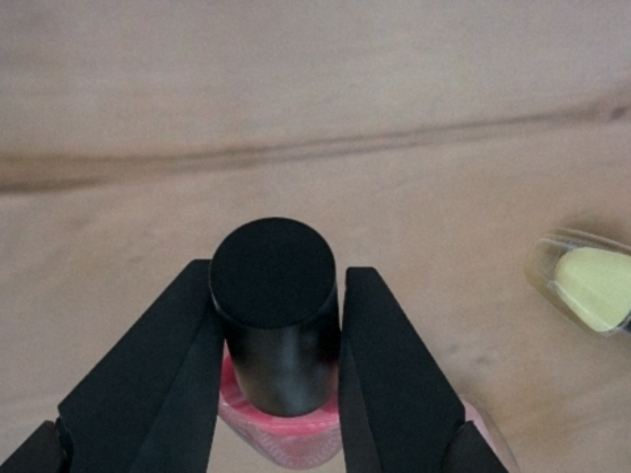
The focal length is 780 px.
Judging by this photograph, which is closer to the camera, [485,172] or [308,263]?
[308,263]

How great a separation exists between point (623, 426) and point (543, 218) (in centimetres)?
8.0

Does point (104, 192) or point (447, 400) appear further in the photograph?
point (104, 192)

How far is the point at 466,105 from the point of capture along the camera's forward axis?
0.628 feet

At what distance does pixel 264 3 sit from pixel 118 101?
0.038 m

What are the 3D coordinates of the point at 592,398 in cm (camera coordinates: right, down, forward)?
(8.4, 4.9, 23.3)

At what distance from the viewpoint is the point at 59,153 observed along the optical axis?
6.44 inches

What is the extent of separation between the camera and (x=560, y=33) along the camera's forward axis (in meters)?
0.194

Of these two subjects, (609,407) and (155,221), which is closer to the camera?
(155,221)

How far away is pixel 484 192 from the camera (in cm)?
20.0

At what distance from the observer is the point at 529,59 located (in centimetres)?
19.4

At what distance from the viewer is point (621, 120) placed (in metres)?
0.208

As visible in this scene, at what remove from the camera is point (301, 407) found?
0.111 metres

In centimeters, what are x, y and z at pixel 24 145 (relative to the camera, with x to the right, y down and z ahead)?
(-6.0, -1.9, 16.1)

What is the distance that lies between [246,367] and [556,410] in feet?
0.512

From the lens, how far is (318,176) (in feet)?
0.604

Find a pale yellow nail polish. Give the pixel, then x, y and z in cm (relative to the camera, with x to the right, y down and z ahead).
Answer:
[609,284], at (7.6, 1.2, 19.9)

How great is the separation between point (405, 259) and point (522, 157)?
1.62 inches
